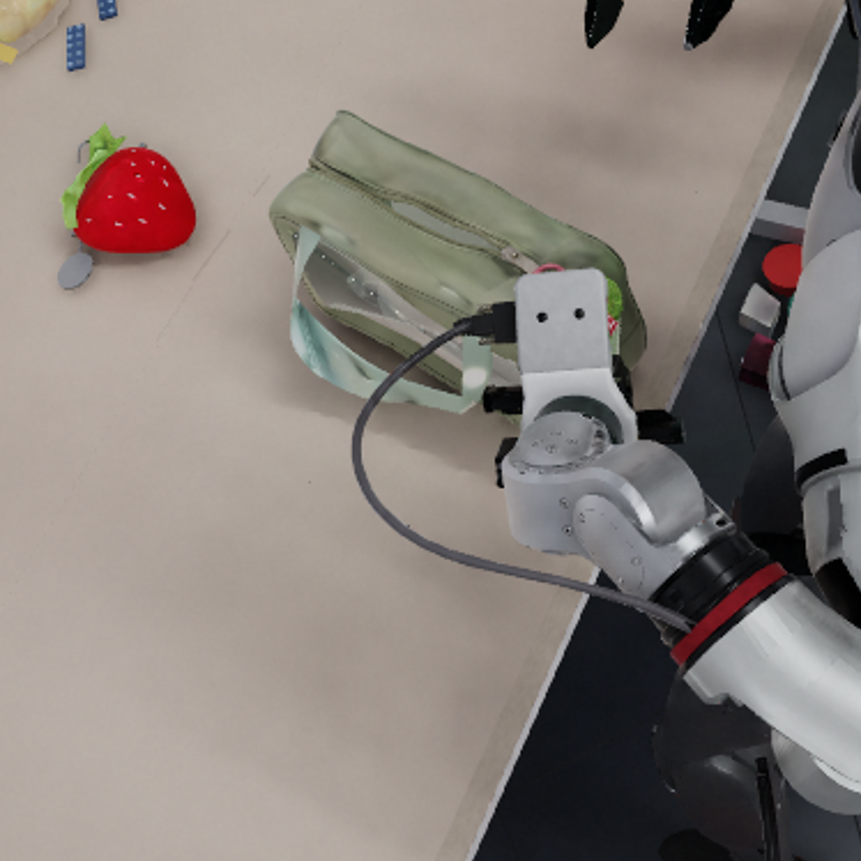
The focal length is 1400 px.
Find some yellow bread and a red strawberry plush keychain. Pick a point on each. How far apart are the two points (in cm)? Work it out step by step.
Yellow bread: at (8, 24), depth ≈ 126.4 cm
Red strawberry plush keychain: at (113, 215), depth ≈ 110.8 cm
Gap across the image ≈ 23.7 cm
Depth gap = 126.4 - 110.8 = 15.6 cm
Straight-line distance = √(gap across the image² + depth gap²) = √(23.7² + 15.6²) = 28.4 cm
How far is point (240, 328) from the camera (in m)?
1.089
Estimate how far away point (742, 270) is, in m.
1.944
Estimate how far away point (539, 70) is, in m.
1.160
